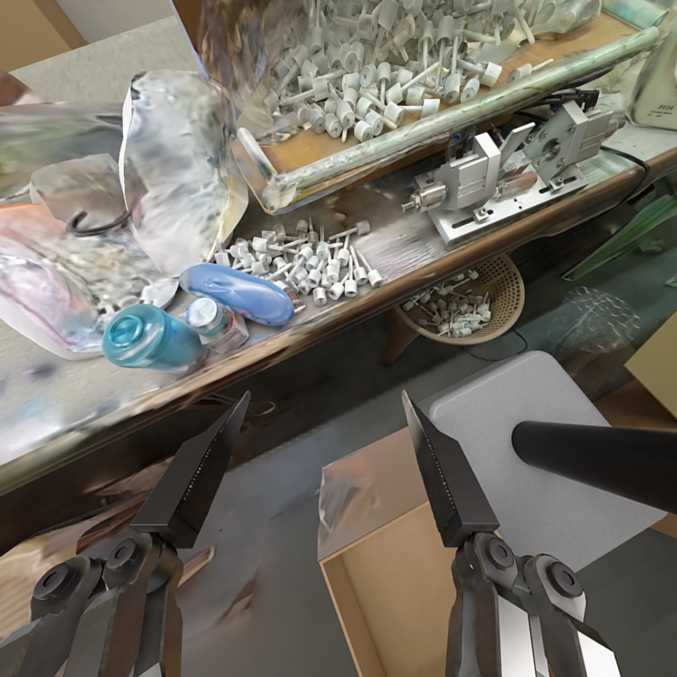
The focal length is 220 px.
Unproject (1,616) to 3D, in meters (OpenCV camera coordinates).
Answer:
(-0.769, 0.635, 0.493)

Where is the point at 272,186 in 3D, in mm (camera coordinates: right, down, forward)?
(-89, -205, 291)

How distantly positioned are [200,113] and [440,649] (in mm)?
1172

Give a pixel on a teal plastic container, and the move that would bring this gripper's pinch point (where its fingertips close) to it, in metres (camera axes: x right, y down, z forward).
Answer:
[191,350], offset (-0.201, -0.011, 0.184)

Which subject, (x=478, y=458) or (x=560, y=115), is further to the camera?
(x=478, y=458)

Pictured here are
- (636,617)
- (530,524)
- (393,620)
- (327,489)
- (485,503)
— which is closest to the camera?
(485,503)

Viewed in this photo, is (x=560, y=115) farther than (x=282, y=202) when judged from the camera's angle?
Yes

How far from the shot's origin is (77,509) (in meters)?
0.91

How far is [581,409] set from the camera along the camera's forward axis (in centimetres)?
66.5

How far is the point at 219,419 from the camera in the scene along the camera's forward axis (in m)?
0.10

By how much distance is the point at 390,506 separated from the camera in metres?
0.49

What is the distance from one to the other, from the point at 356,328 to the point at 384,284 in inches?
28.49

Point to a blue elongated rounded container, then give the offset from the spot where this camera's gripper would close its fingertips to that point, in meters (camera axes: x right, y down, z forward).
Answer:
(217, 287), offset (-0.169, -0.102, 0.190)

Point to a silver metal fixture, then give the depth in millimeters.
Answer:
(551, 151), 352 millimeters

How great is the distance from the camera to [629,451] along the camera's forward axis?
37.8 centimetres

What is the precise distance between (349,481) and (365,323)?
704 millimetres

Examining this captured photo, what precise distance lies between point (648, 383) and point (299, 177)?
39.14 inches

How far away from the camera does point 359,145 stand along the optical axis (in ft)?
0.95

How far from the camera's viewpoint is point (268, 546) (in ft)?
2.72

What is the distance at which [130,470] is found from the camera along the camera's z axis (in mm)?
945
